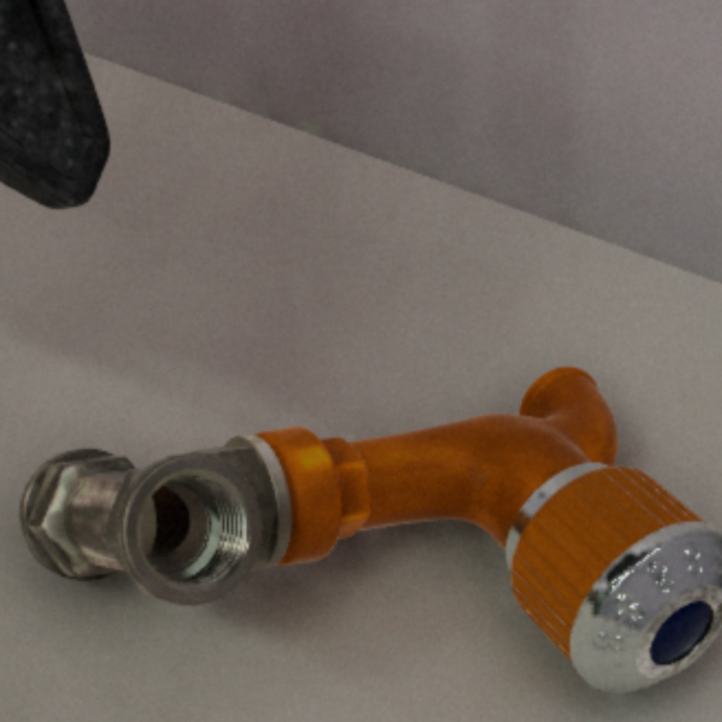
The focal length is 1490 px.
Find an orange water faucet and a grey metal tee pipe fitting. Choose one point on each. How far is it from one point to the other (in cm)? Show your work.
Orange water faucet: at (613, 586), depth ≈ 27.2 cm
Grey metal tee pipe fitting: at (192, 558), depth ≈ 26.6 cm
Difference across the image ≈ 7.6 cm
Depth difference = 27.2 - 26.6 = 0.6 cm
Distance = √(difference across the image² + depth difference²) = √(7.6² + 0.6²) = 7.6 cm
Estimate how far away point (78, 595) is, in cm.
29.5
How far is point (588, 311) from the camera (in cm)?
40.0
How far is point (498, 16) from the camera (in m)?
0.435
